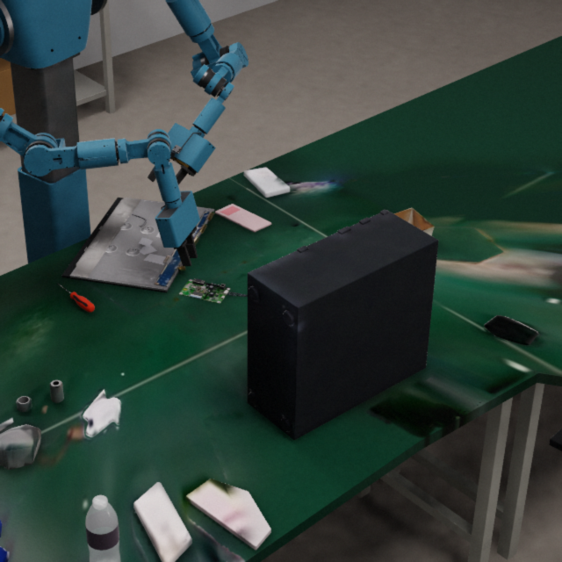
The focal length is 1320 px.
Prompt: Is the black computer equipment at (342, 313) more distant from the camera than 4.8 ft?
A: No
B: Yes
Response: B

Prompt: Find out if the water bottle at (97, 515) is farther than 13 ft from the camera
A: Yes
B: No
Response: B

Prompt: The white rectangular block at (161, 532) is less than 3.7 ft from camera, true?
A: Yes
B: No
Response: B

